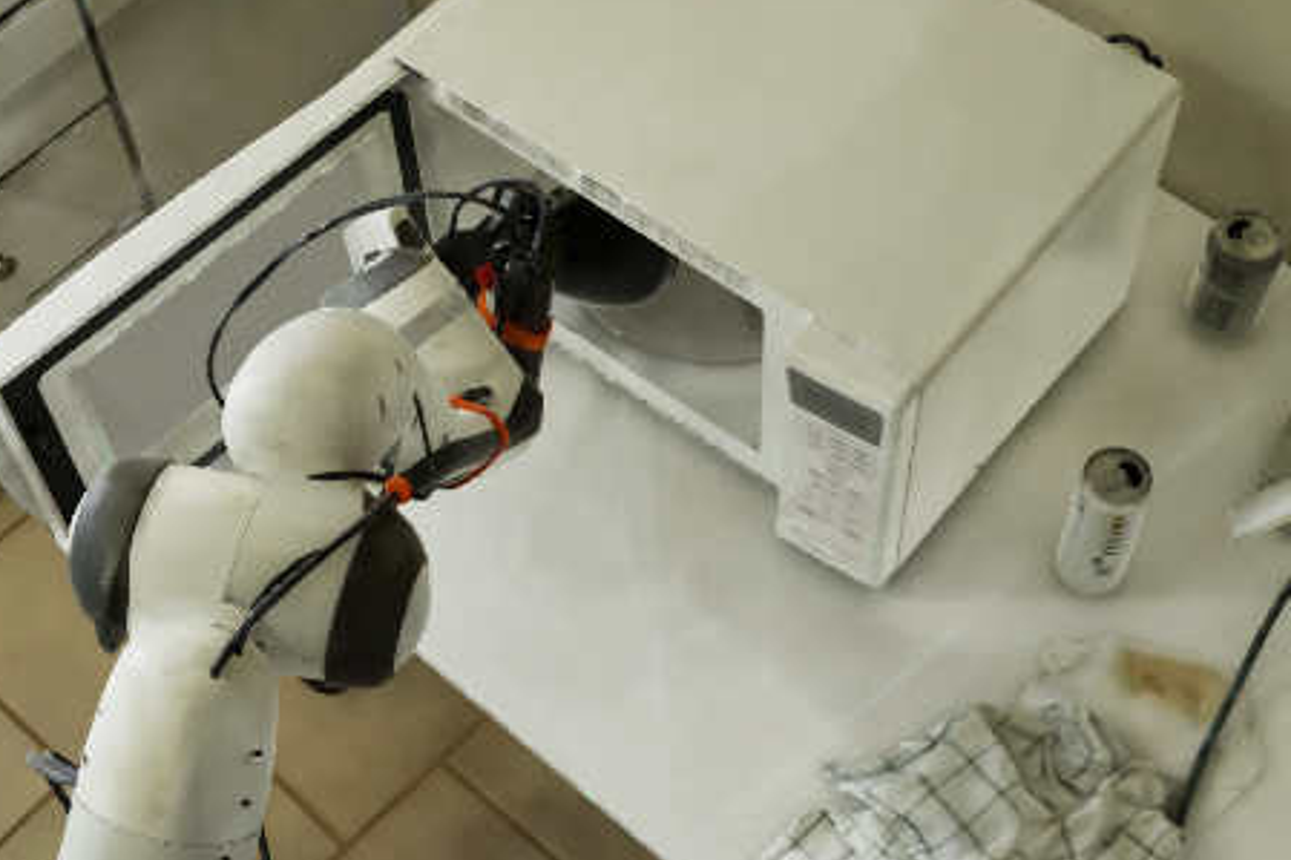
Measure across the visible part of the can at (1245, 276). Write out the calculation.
True span ≈ 6.6 cm
Endpoints: (1198, 261), (1273, 286)
Span in the image = sqrt((1273 - 1198)^2 + (286 - 261)^2) = 79 px
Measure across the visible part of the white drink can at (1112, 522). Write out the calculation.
True span ≈ 5.8 cm
Endpoints: (1070, 508), (1138, 531)
Span in the image = sqrt((1138 - 1070)^2 + (531 - 508)^2) = 72 px
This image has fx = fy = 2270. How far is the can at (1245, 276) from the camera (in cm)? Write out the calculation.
Depth = focal length * true span / span in the image = 2270 * 6.6 / 79 = 189.6 cm
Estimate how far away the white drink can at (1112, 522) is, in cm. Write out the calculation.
Depth = focal length * true span / span in the image = 2270 * 5.8 / 72 = 182.9 cm
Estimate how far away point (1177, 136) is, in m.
2.071
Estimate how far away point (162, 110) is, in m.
2.659
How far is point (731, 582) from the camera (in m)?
1.941
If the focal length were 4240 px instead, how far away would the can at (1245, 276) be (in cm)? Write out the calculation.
Depth = focal length * true span / span in the image = 4240 * 6.6 / 79 = 354.2 cm
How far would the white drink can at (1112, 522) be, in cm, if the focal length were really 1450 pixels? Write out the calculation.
Depth = focal length * true span / span in the image = 1450 * 5.8 / 72 = 116.8 cm
